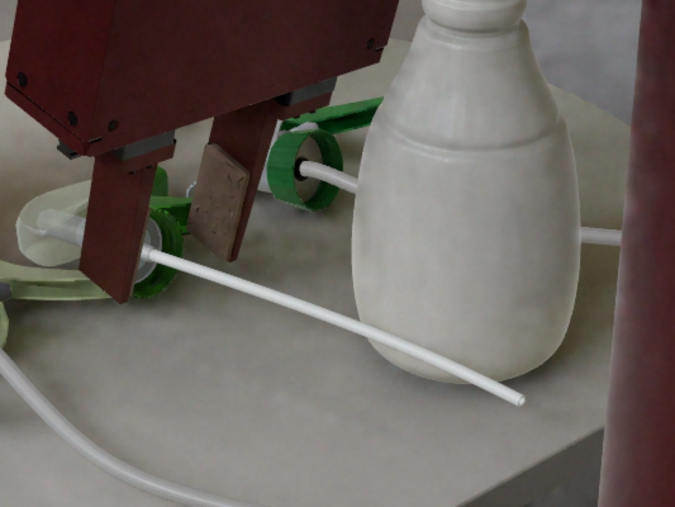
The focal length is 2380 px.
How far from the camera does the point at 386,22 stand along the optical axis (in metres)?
0.844

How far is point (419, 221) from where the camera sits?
78.5cm

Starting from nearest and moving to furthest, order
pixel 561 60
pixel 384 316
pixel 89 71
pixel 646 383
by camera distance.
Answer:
pixel 646 383, pixel 89 71, pixel 384 316, pixel 561 60

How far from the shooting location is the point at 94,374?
82.3cm

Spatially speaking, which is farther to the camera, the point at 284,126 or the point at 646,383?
the point at 284,126

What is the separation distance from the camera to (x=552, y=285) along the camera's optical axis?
31.56 inches

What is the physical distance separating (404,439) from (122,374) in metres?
0.104

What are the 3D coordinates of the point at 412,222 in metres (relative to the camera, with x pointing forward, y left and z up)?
(0.786, -0.025, 0.010)

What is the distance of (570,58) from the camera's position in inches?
45.68

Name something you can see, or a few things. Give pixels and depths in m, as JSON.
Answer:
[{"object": "white plastic bottle", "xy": [462, 126], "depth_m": 0.775}]

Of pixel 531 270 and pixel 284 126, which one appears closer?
pixel 531 270

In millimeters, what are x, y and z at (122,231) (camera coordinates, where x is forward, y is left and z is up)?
(824, 74, 8)

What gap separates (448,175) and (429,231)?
2.0 centimetres

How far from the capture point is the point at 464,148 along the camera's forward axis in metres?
0.776

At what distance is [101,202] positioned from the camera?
0.827 metres

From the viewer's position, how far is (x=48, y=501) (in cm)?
75.5

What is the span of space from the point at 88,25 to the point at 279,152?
189 millimetres

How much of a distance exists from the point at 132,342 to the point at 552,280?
15.3 centimetres
